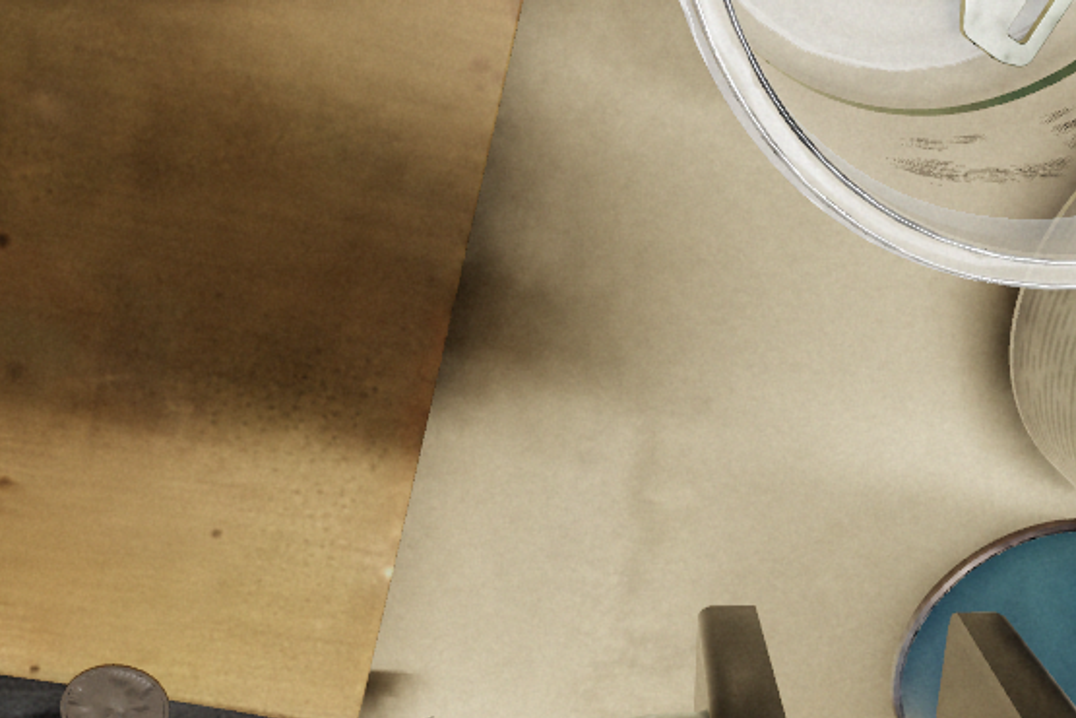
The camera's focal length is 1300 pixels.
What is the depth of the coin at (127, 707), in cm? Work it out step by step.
Actual span ≈ 1.8 cm
Opposite edges: (60, 707), (168, 707)
Apparent span = 168 - 60 = 108 px
Depth = focal length * actual span / apparent span = 1300 * 1.8 / 108 = 21.7 cm
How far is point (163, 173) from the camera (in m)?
0.187
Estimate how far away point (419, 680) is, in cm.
26.1
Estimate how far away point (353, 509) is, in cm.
21.7
